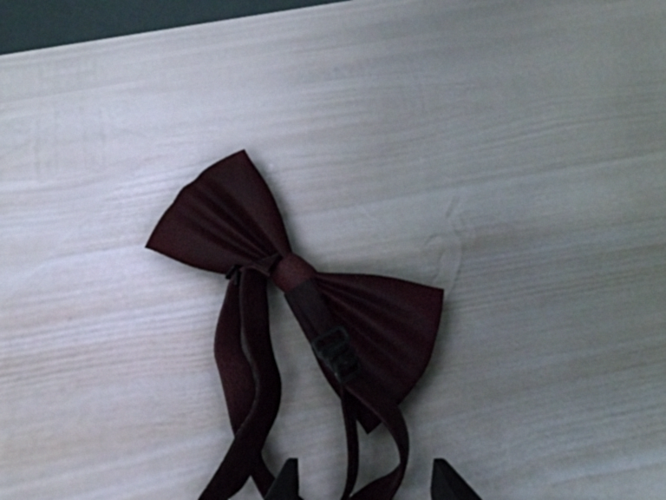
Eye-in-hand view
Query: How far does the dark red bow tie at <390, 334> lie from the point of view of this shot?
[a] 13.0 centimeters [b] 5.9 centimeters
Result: [a] 13.0 centimeters
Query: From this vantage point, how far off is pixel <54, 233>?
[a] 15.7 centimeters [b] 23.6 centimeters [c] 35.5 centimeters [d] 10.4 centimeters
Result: [a] 15.7 centimeters
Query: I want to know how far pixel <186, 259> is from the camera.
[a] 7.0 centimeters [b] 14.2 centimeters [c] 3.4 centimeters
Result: [b] 14.2 centimeters
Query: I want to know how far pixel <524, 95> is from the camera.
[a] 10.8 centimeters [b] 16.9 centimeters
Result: [b] 16.9 centimeters
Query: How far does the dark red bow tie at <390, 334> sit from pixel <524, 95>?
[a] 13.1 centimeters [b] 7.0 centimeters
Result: [a] 13.1 centimeters
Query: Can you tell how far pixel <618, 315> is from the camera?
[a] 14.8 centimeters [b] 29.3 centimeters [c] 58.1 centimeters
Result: [a] 14.8 centimeters
